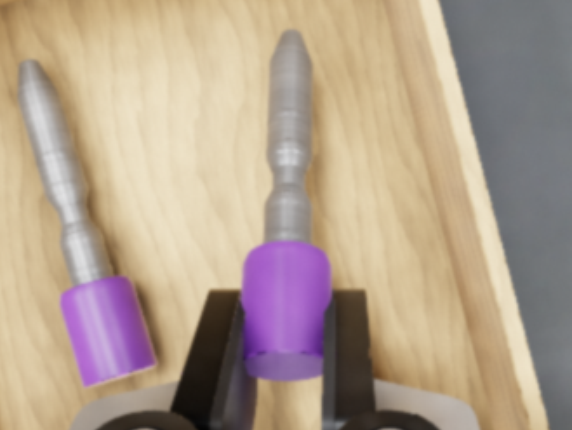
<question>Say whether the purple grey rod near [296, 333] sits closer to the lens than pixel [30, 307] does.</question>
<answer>yes</answer>
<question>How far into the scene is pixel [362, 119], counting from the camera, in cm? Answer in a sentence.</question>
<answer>From where the picture was taken, pixel [362, 119] is about 15.5 centimetres away.</answer>
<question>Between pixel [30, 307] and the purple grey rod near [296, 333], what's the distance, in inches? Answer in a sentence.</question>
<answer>The vector from pixel [30, 307] to the purple grey rod near [296, 333] has a length of 2.8 inches.</answer>
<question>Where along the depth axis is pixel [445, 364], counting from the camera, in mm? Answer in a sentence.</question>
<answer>From where the picture was taken, pixel [445, 364] is about 150 millimetres away.</answer>
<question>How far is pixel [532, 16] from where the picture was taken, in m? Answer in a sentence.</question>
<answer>Measured from the camera, pixel [532, 16] is 0.165 metres away.</answer>
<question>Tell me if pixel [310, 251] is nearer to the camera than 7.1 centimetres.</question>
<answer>no</answer>
